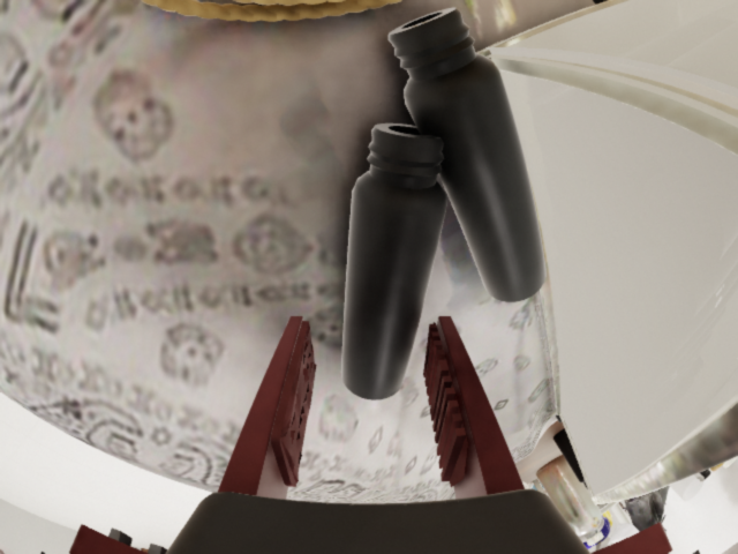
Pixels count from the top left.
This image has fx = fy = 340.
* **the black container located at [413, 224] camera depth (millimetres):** 72
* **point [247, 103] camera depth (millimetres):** 66
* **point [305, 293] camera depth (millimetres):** 104
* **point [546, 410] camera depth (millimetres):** 255
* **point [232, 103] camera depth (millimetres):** 65
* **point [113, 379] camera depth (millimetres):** 80
